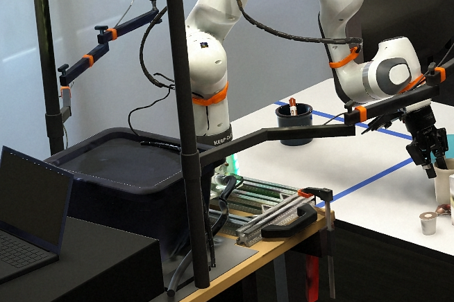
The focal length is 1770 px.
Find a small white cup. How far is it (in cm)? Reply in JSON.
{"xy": [427, 226], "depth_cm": 425.1}
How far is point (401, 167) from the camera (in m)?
4.658
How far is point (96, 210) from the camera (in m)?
4.108
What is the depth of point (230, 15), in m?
4.208
